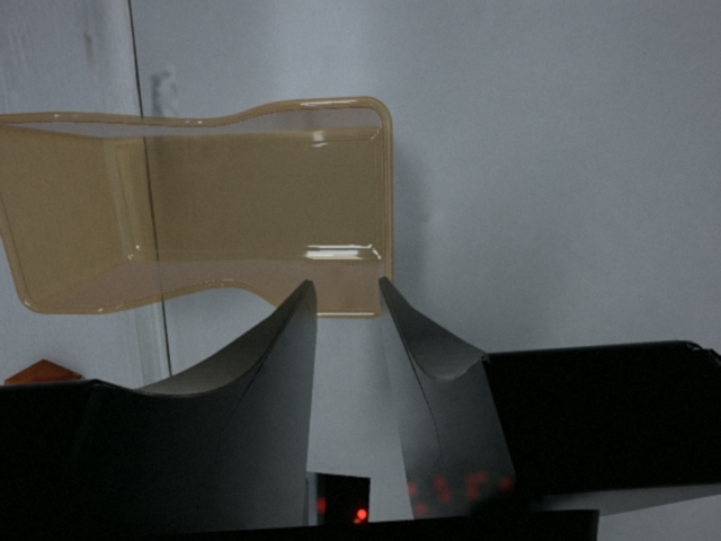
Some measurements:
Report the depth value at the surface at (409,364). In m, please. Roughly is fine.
The surface at (409,364) lies at roughly 0.08 m from the camera.

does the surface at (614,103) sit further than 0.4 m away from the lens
no

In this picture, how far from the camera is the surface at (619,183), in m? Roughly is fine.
The estimated depth of the surface at (619,183) from the camera is 0.20 m.

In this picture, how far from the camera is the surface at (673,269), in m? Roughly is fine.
The range from the camera to the surface at (673,269) is 0.21 m.

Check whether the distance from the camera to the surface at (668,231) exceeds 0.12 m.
yes

